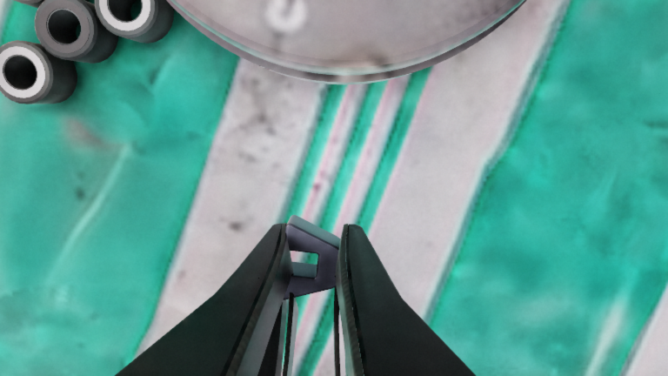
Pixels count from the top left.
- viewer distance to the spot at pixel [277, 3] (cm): 11.4
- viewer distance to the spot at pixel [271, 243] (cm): 9.6
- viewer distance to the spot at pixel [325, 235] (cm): 10.7
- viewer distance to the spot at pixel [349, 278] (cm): 8.3
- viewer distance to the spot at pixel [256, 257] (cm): 8.9
